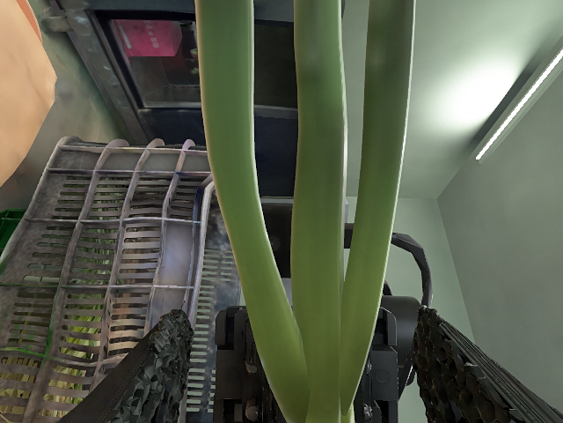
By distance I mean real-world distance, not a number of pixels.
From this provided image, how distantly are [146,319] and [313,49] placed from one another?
0.467 meters

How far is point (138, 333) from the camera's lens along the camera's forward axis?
1.492 feet

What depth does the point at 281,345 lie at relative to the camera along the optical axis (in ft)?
0.273

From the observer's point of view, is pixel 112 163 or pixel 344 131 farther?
pixel 112 163

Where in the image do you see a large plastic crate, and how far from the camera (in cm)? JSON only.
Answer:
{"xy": [195, 220], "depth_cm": 52.3}

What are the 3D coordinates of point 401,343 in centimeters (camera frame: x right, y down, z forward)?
(9.1, 10.0, 25.0)

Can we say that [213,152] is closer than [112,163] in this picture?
Yes

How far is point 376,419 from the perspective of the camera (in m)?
0.169

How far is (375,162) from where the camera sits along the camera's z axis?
0.085 meters

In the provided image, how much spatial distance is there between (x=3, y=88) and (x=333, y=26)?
0.848 feet

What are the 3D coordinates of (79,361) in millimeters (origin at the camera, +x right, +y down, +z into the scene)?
(-275, 204, 447)

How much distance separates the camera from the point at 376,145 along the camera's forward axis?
0.276ft

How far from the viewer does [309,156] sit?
0.081 meters

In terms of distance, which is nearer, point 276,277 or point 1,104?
point 276,277

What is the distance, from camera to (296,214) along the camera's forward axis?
0.277 feet

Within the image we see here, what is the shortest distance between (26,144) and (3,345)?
36.5 cm

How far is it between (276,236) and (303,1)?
11.3 centimetres

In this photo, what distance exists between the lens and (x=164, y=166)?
57.4 centimetres
